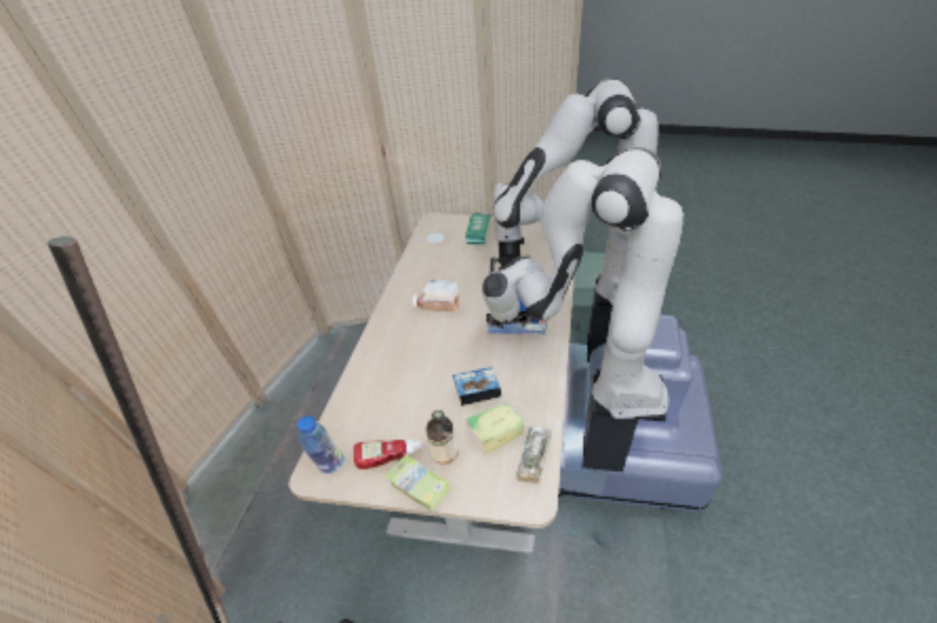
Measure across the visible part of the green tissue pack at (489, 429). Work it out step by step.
Real span ≈ 14.1 cm
Edges: (472, 439), (517, 414)
Span in pixels = √((517 - 472)² + (439 - 414)²) = 51 px
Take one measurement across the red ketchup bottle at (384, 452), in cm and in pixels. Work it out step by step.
Real span ≈ 13.4 cm
Edges: (353, 456), (406, 450)
Span in pixels = √((406 - 353)² + (456 - 450)²) = 53 px
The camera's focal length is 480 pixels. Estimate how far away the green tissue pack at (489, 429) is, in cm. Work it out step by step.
Distance = focal length × real span / span in pixels = 480 × 14.1 / 51 = 132.7 cm
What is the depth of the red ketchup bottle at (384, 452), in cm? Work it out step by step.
Distance = focal length × real span / span in pixels = 480 × 13.4 / 53 = 121.4 cm
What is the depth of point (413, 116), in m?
2.024
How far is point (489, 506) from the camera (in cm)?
120.3
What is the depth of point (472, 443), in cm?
133.2
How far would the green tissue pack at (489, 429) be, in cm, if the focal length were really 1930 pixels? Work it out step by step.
Distance = focal length × real span / span in pixels = 1930 × 14.1 / 51 = 533.6 cm
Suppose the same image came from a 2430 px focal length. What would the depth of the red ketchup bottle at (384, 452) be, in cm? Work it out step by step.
Distance = focal length × real span / span in pixels = 2430 × 13.4 / 53 = 614.4 cm
